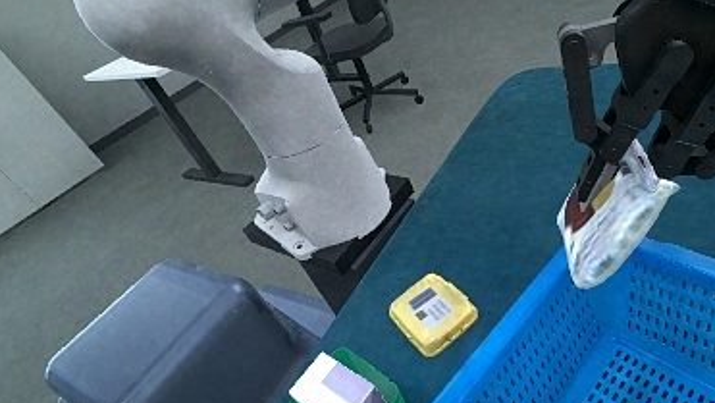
* **spatial distance the spot at pixel [149, 384] to the small white snack packet located at [588, 253]:** 0.515 metres
* **spatial distance the white purple box located at [332, 386] to the spot at pixel [305, 157]:** 0.264 metres
* **spatial distance the spot at pixel [291, 307] to the spot at pixel [465, 396]:** 0.829 metres
* **spatial distance the spot at pixel [617, 240] to the spot at pixel [503, 99]:** 0.616 metres
* **viewer distance to the white purple box located at [332, 386]:** 0.362 metres
* **greater camera distance (the spot at pixel [191, 276], the small white snack packet located at [588, 253]):** The spot at pixel [191, 276]
